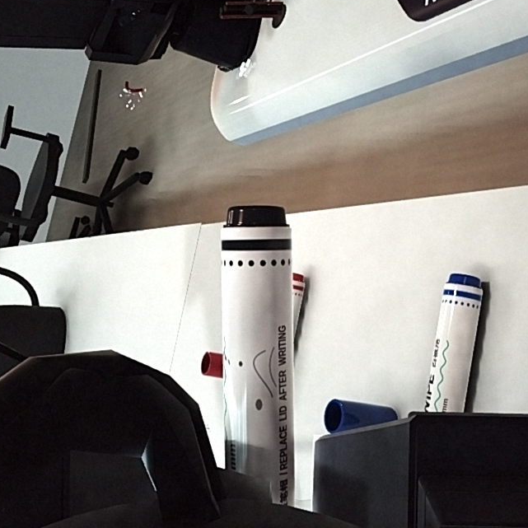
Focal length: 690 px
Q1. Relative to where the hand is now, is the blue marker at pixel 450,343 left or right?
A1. right

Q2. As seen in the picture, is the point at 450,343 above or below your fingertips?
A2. above

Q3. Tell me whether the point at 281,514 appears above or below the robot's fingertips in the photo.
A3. below

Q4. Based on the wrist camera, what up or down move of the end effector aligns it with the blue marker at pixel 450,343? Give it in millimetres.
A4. 7 up

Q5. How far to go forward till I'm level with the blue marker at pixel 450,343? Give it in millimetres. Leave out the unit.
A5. 117

